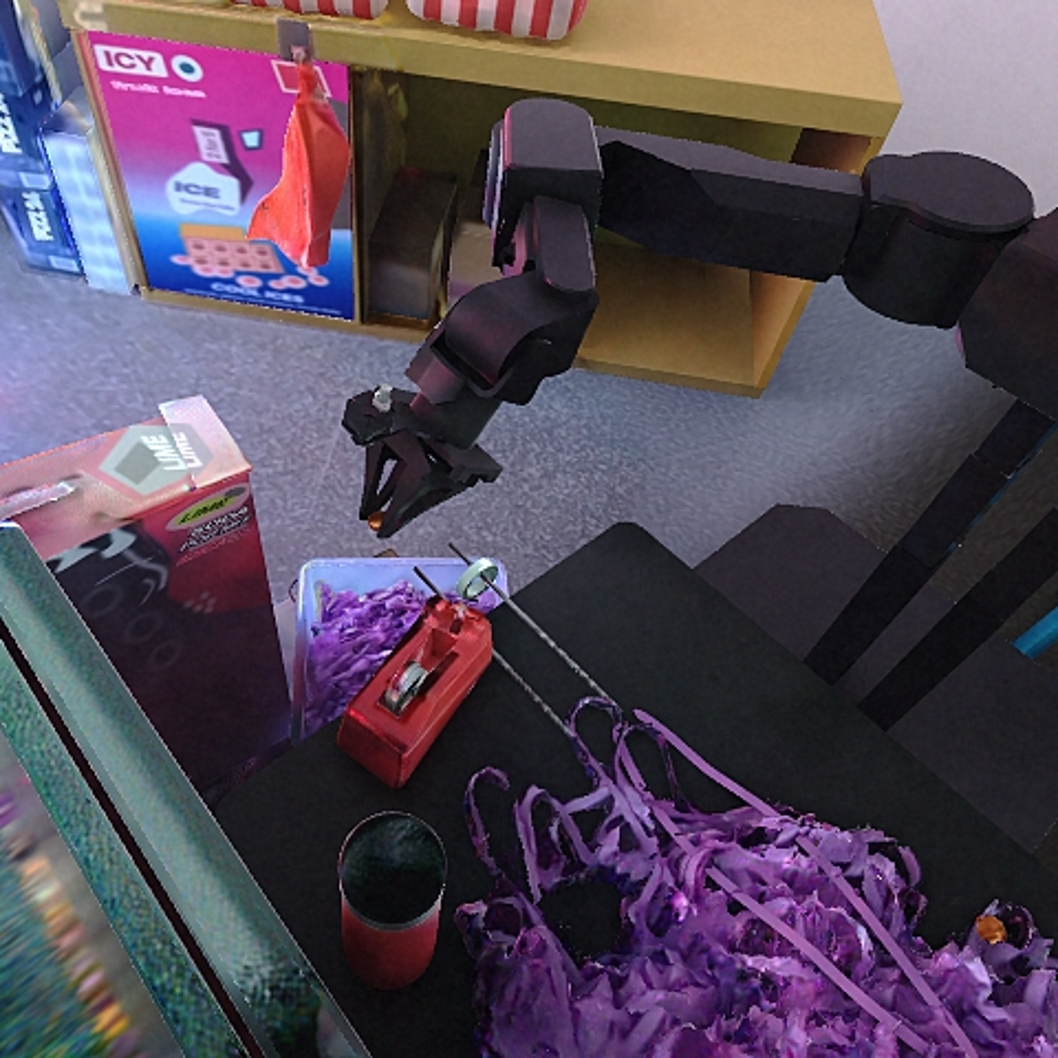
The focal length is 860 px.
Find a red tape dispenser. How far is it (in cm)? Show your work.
Position in the image: (411, 732)
Edges: (361, 764), (472, 608)
Apparent size = √((472 - 361)² + (764 - 608)²) = 191 px
Actual size ≈ 15.5 cm
Distance from the camera = focal length × actual size / apparent size = 860 × 15.5 / 191 = 69.8 cm
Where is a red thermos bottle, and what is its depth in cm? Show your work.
Position in the image: (371, 953)
Edges: (343, 942), (433, 945)
Apparent size = √((433 - 343)² + (945 - 942)²) = 90 px
Actual size ≈ 5.7 cm
Distance from the camera = focal length × actual size / apparent size = 860 × 5.7 / 90 = 54.5 cm
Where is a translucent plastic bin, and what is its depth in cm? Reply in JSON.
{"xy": [369, 580], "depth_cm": 126.5}
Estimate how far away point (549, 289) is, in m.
0.62
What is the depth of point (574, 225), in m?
0.69
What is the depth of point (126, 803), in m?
0.51
